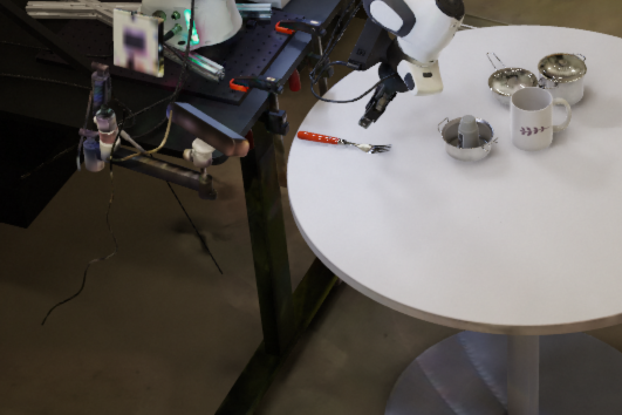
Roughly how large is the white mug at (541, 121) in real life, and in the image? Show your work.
Actual size ~ 11.9 cm
Edges: (541, 88), (541, 149)
Size in pixels = 149 - 88 = 61 px
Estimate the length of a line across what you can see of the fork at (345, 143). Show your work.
Actual size ~ 19.0 cm
Edges: (297, 136), (390, 150)
Size in pixels = sqrt((390 - 297)**2 + (150 - 136)**2) = 94 px
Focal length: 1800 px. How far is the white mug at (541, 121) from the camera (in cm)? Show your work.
Depth = focal length * actual size / size in pixels = 1800 * 11.9 / 61 = 351.1 cm
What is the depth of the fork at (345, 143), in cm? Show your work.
Depth = focal length * actual size / size in pixels = 1800 * 19.0 / 94 = 363.8 cm
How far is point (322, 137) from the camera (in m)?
3.531
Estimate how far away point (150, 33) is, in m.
2.908
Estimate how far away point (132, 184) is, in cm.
463.8
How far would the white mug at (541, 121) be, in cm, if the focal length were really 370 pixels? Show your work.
Depth = focal length * actual size / size in pixels = 370 * 11.9 / 61 = 72.2 cm
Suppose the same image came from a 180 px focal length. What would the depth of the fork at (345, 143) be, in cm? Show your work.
Depth = focal length * actual size / size in pixels = 180 * 19.0 / 94 = 36.4 cm
